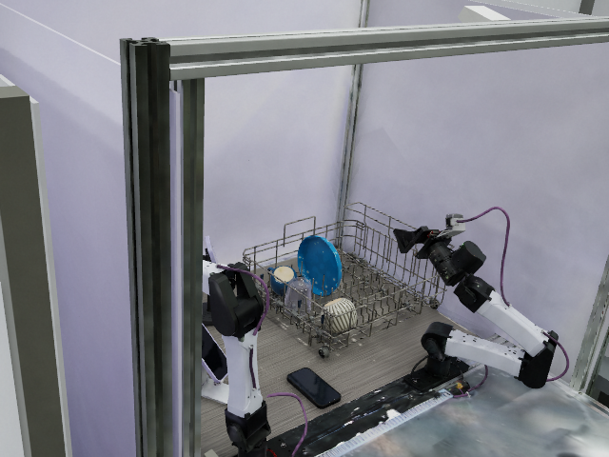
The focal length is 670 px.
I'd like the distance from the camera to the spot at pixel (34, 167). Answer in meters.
0.68 m
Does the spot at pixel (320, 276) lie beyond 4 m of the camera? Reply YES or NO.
NO
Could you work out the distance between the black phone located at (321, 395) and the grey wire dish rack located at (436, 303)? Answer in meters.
0.59 m
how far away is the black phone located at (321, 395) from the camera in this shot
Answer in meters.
1.73 m
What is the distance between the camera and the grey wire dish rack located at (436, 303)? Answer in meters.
2.14 m
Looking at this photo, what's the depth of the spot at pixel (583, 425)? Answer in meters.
1.72 m
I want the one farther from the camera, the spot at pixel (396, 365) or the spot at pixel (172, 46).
the spot at pixel (396, 365)
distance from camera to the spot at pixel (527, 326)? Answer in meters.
1.68 m
